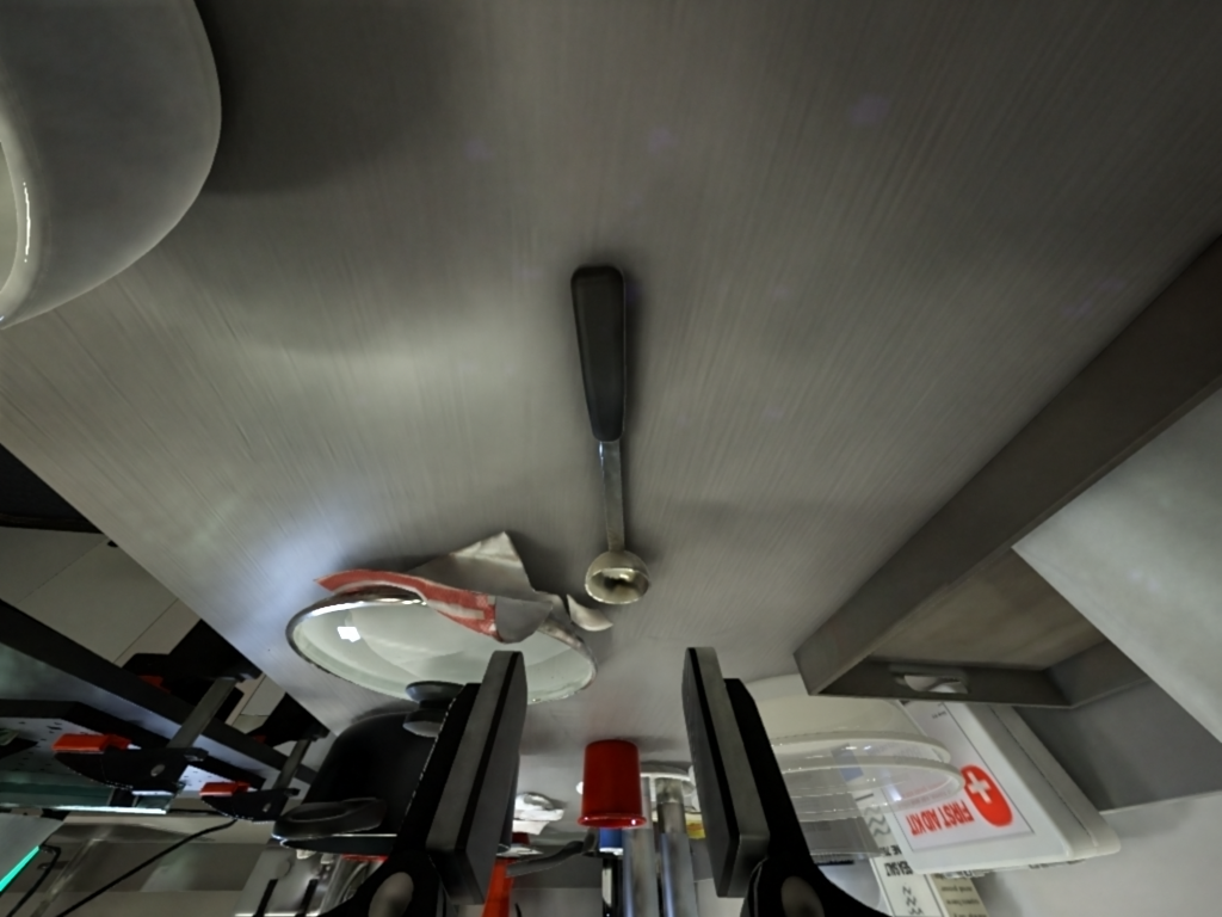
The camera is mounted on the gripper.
Work out how long the red cup at (x=618, y=806) is. Tell me briefly.
Probably 11.7 centimeters.
Is the red cup at (x=618, y=806) small enough across to fit a 3.5 centimeters opening? (Y/N)
N
distance from the gray tray at (x=968, y=596) to the red striped towel at (x=500, y=611)? Tell me briefly.
Looks like 34.2 centimeters.
